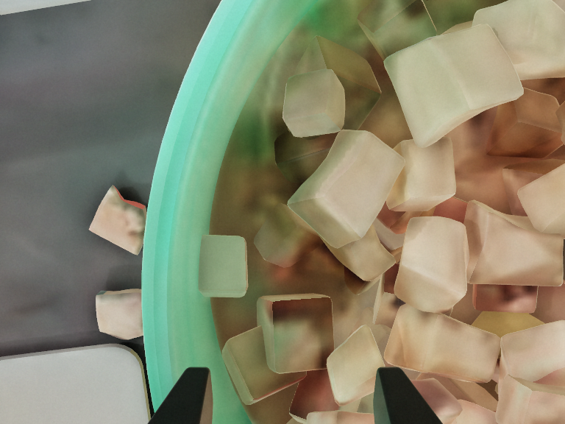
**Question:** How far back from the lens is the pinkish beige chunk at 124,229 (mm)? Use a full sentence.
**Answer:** Seen from the camera, the pinkish beige chunk at 124,229 lies at a depth of 267 mm.

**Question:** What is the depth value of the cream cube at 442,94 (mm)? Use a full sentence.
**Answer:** The camera is separated from the cream cube at 442,94 by 162 mm.

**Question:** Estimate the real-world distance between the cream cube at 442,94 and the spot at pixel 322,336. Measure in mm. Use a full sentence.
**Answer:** A straight line from the cream cube at 442,94 to the spot at pixel 322,336 would be 86 mm long.

